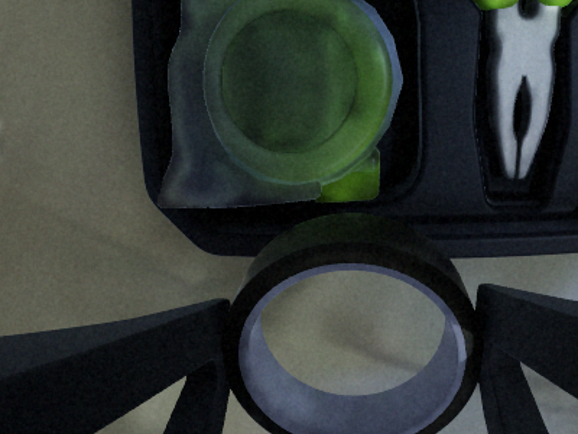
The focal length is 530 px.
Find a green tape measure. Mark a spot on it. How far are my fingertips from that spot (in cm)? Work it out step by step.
Where the fingertips would meet: pixel (353, 322), depth ~ 10.4 cm
Green tape measure: pixel (294, 104), depth ~ 13.4 cm
Forward = object depth - fingertip depth = 13.4 - 10.4 = 3.0 cm
Right of the fingertips ~ -1.6 cm
Down from the fingertips ~ -4.7 cm
Total distance = sqrt(forward**2 + right**2 + down**2) = sqrt(3.0**2 + (-1.6)**2 + (-4.7)**2) = 5.8 cm
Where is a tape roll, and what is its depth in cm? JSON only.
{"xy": [425, 408], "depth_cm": 10.1}
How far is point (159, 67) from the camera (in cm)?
13.9
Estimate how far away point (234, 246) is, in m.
0.145
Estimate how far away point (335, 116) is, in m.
0.135
